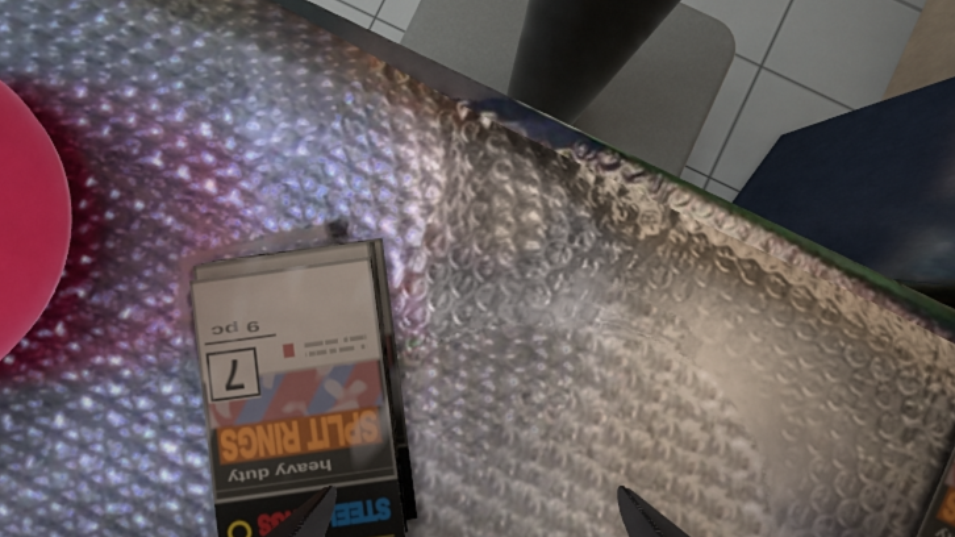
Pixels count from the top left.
### Left or right: which way must the jaws travel to line up with the packet at column 401, row 438?
left

### If I'm looking through this camera, how far away is the packet at column 401, row 438? (in centimetres)
roughly 13.5 centimeters

### What distance separates point column 317, row 488 from the camera? (in centimetres)
roughly 12.7 centimeters

### how far should the hand go to the side and up or down to be in front of point column 45, row 184
(in centimetres)
left 15.1 centimeters, up 8.8 centimeters

### L/R offset to point column 317, row 488 from the tips? (in centimetres)
left 5.8 centimeters

### If I want the fingers aimed exactly at point column 407, row 490, how do I shift them without going forward? (in centimetres)
left 2.7 centimeters, down 2.9 centimeters

### Up or down in my own frame, to aim at point column 317, row 488?
down

